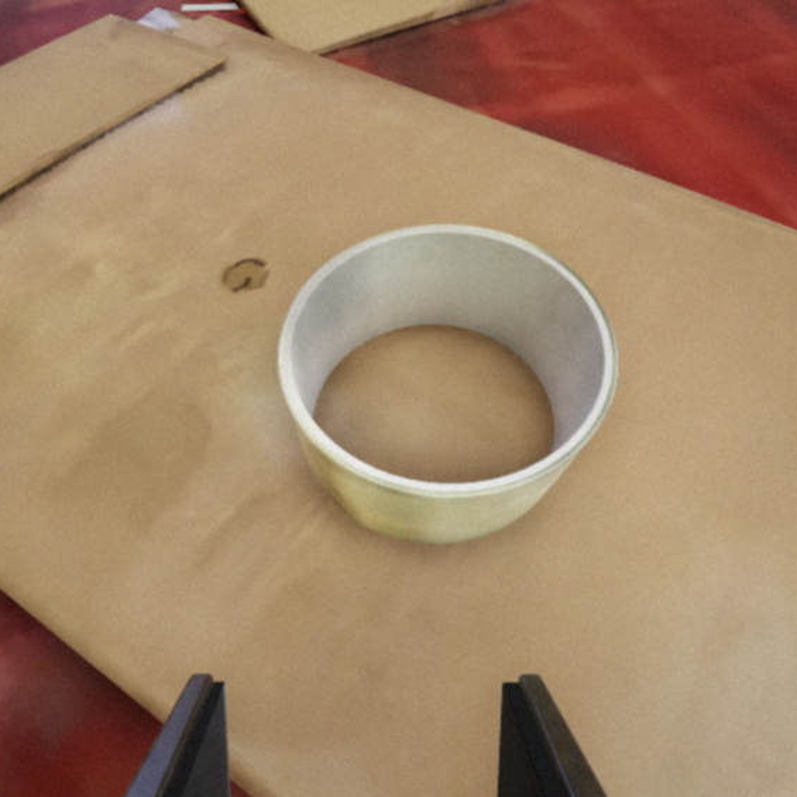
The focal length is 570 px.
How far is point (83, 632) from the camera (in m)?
0.17
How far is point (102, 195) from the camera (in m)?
0.25
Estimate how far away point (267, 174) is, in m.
0.26
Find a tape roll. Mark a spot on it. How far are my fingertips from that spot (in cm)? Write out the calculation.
Where the fingertips would meet: at (365, 746), depth ≈ 10.6 cm
Tape roll: at (504, 289), depth ≈ 18.3 cm
Ahead = object depth - fingertip depth = 18.3 - 10.6 = 7.7 cm
Right of the fingertips ≈ 4.5 cm
Down from the fingertips ≈ -10.1 cm
Distance = √(ahead² + right² + down²) = √(7.7² + 4.5² + (-10.1)²) = 13.5 cm
